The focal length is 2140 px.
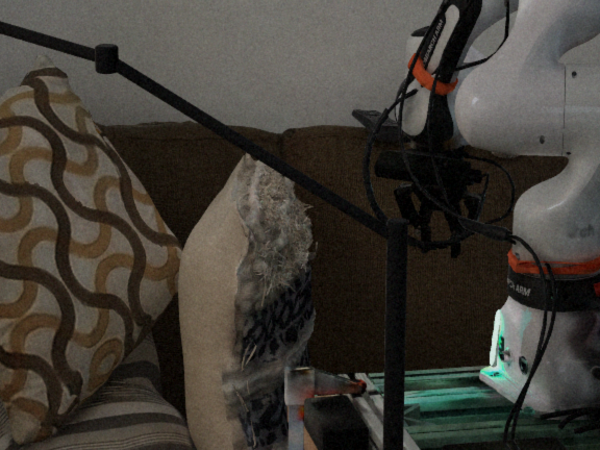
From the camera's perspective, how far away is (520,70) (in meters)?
2.514

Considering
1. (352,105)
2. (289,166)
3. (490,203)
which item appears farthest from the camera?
(352,105)

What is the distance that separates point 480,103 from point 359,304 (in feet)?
2.969

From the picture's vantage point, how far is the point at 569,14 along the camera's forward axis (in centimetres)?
253.4

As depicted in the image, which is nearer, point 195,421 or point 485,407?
point 485,407

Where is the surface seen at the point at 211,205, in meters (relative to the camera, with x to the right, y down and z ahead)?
(-0.128, -0.028, 3.111)

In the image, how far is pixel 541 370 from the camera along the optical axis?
8.274 ft

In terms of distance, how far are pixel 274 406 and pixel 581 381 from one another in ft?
1.899

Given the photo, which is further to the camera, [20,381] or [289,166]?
[20,381]

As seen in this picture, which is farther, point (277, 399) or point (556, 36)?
point (277, 399)

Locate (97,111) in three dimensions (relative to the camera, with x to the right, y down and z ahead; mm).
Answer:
(-344, -192, 3646)

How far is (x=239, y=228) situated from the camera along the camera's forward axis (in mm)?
2833

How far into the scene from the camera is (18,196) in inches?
117.45

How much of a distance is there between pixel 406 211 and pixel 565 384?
73.5cm

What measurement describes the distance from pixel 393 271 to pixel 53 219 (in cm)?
88.5

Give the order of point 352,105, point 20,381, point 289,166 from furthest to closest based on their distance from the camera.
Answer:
point 352,105 > point 20,381 > point 289,166

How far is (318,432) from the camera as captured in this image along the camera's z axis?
2.515 metres

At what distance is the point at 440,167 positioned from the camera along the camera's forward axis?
305.0 centimetres

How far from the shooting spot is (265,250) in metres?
2.909

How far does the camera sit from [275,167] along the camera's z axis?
2.215 m

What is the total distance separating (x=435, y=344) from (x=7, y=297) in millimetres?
748

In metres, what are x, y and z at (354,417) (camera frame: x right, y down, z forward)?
(0.064, 0.227, 2.529)

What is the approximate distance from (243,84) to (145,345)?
2.098 ft
